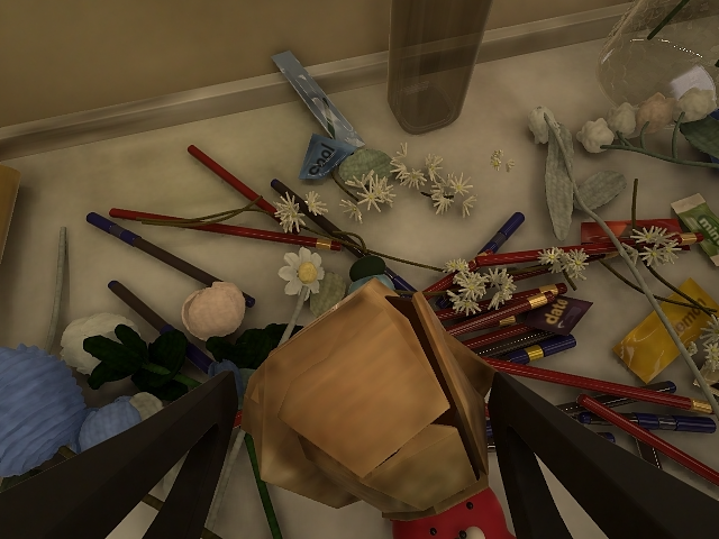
distance camera the red stick at <488, 261>
A. 131 mm B. 250 mm
B.

How far apart are the artificial flower at <108, 358> and the grey green leaf stem at <560, 136> in real space, point to point?
A. 349 mm B. 718 mm
A.

Measure how far the brown faceted ball at <378, 429> and the red stick at <488, 261> are from each other.
A. 748 mm B. 377 mm C. 96 mm D. 190 mm
D.

Estimate the true distance between the surface at <310, 418> and the surface at <280, 493>.
A. 174 mm B. 101 mm C. 300 mm
A.

Can you tell how far the artificial flower at <108, 358> is from the camera?
A. 220 mm B. 37 mm C. 122 mm D. 67 mm
A.

How far away from the viewer does the grey green leaf stem at <560, 136> sit?
A. 779 mm B. 295 mm C. 1267 mm D. 479 mm
B.

Could you estimate how far the brown faceted ball at <378, 429> is from the camera?
A. 84 mm B. 57 mm
A.

Tell me how far into the scene the surface at <310, 418> sits, measured from the camera.
A. 50 mm B. 17 mm C. 30 mm D. 85 mm
D.

